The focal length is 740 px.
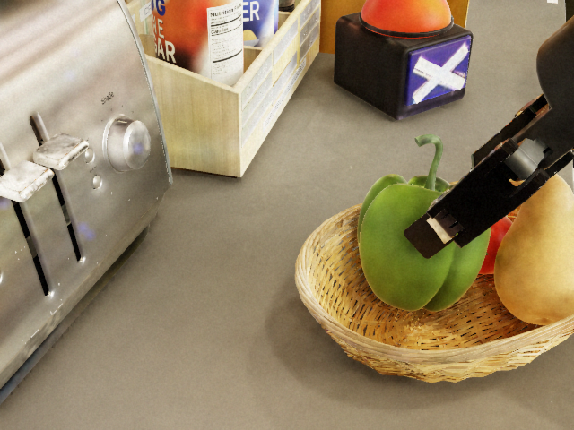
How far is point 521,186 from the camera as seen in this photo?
0.35 meters

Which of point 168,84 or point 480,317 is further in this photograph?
point 168,84

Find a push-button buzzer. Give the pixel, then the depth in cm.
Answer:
(423, 52), 70.7 cm

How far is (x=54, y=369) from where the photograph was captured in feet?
1.53

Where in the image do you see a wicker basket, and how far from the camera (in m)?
[490,357], 0.411 m

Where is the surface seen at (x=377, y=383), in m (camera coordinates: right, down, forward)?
(0.056, 0.104, 0.457)

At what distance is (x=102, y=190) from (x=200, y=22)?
18.4 cm

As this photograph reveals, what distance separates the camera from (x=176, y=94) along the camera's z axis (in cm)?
61.3

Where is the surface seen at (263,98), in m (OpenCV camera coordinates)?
(-0.021, -0.105, 0.668)

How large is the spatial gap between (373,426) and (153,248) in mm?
228

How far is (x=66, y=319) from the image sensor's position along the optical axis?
1.598 feet

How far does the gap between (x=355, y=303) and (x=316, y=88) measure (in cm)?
34.9

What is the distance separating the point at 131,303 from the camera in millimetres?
517

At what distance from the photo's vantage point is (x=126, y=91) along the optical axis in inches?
19.55

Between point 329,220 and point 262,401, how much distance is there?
0.13 metres

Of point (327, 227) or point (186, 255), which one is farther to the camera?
point (186, 255)

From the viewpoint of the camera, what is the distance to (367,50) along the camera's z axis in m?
0.74

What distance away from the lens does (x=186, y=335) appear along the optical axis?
49.1 cm

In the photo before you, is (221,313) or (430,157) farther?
(430,157)
